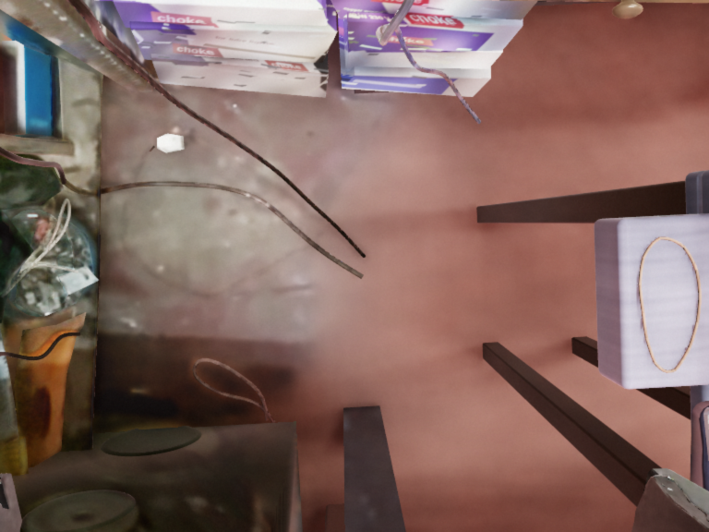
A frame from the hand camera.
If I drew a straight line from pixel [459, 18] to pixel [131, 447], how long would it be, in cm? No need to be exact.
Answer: 70 cm
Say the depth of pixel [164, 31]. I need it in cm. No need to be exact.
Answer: 75 cm
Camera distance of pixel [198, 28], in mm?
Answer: 735 mm
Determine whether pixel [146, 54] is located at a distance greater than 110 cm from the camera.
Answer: no
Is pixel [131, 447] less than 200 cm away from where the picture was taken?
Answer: yes
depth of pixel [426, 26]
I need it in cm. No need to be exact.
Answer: 68 cm
